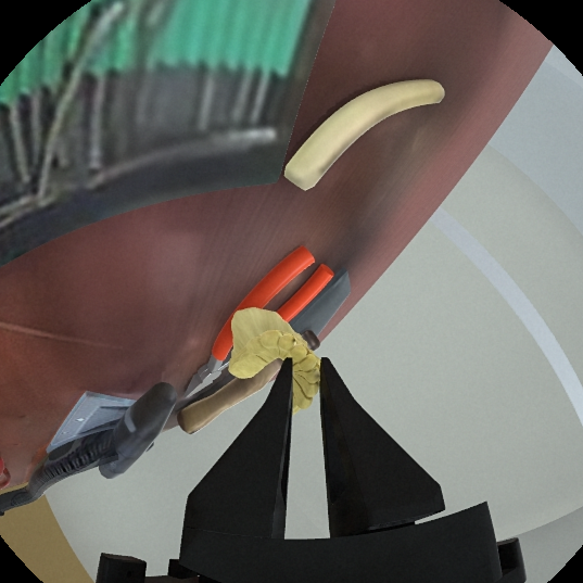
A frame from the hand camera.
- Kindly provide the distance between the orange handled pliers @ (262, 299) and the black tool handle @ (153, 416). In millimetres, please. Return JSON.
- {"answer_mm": 88}
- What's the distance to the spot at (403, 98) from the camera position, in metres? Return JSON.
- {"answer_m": 0.067}
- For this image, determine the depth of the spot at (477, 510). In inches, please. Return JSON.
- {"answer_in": 1.2}
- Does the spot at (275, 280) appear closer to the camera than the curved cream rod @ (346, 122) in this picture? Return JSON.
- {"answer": false}
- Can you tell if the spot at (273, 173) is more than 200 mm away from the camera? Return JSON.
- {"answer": false}
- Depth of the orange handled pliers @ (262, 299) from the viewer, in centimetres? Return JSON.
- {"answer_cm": 12.6}
